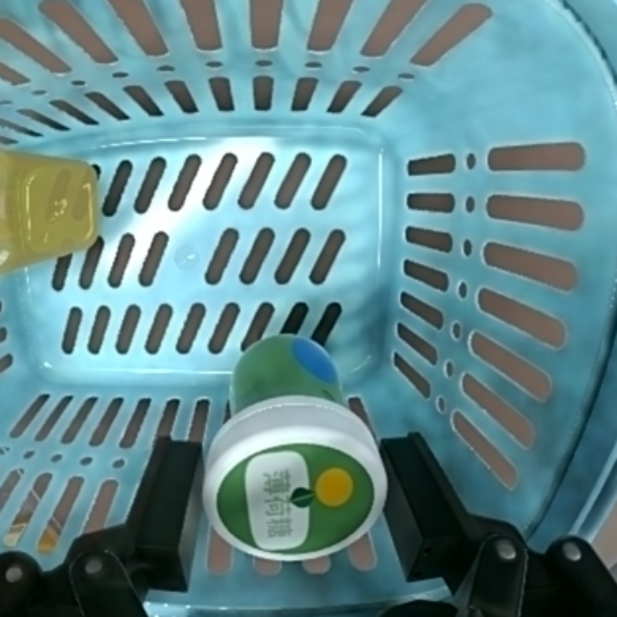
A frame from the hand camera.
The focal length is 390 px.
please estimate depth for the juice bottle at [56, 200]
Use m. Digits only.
0.158
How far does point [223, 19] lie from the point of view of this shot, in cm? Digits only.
9.4
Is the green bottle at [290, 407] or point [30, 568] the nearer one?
point [30, 568]
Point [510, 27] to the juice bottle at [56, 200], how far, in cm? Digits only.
20.0
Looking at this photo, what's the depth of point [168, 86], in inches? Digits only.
8.0
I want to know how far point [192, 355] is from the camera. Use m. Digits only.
0.247
